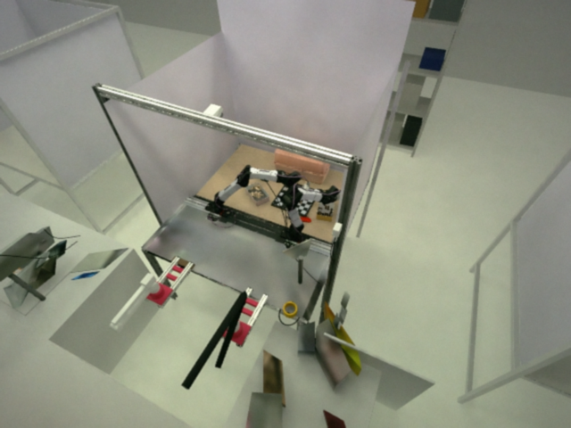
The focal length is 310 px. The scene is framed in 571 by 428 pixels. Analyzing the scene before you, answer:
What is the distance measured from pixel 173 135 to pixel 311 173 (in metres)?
1.012

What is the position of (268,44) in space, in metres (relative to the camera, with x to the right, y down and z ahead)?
(-0.110, -1.128, 2.059)

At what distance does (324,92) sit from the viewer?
2.133 metres

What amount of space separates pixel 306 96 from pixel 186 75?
820mm

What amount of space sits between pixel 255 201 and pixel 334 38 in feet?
3.828

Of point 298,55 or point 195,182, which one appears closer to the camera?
point 298,55

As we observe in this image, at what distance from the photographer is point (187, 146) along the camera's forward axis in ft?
7.171

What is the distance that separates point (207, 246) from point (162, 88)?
1003 millimetres

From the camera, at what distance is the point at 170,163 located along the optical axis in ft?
6.828

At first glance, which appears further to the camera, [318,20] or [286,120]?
[286,120]

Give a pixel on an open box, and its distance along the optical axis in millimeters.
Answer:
(260, 201), 2283 millimeters

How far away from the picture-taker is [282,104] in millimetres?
2350

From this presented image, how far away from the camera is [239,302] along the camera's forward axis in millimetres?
1496

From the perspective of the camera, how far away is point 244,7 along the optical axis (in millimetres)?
1957

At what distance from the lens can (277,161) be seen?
2.435 meters

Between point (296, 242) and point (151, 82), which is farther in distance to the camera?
point (296, 242)

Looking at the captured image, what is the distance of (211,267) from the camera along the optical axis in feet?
6.437

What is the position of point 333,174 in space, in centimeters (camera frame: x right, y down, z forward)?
(38.8, -32.3, 252.2)
